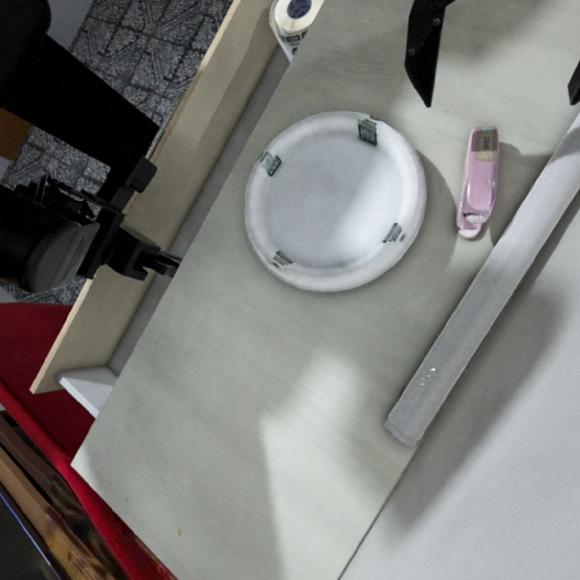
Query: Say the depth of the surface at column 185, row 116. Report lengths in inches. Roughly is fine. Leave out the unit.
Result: 21
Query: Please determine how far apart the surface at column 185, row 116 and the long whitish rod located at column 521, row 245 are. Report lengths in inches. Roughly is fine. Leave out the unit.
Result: 20
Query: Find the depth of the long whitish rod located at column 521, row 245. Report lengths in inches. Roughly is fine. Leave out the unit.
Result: 12
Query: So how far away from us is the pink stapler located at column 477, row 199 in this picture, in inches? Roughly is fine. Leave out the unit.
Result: 13
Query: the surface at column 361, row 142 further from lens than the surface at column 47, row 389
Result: nope
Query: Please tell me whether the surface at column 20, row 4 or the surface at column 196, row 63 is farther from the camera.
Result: surface at column 196, row 63
